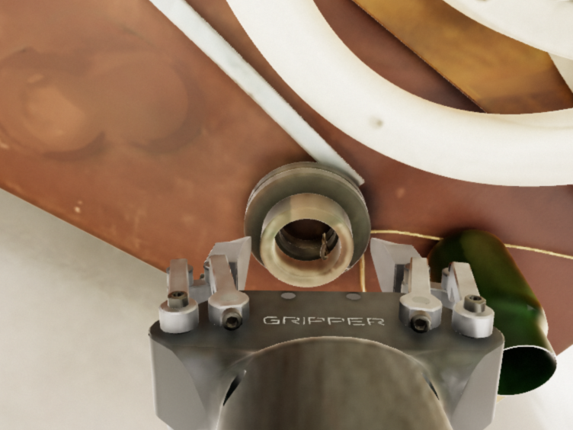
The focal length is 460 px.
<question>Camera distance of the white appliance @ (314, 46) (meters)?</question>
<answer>Roughly 0.148m from the viewpoint.</answer>
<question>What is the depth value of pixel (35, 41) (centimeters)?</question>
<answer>Estimated at 22.0cm.</answer>
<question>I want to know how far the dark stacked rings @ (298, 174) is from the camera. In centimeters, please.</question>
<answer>23.3cm or so.</answer>
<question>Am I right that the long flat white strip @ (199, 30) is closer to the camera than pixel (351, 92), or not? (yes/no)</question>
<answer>No</answer>
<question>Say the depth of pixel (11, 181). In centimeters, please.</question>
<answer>25.7cm.</answer>
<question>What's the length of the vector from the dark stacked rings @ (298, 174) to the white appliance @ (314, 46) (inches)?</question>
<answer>That's roughly 3.6in.</answer>
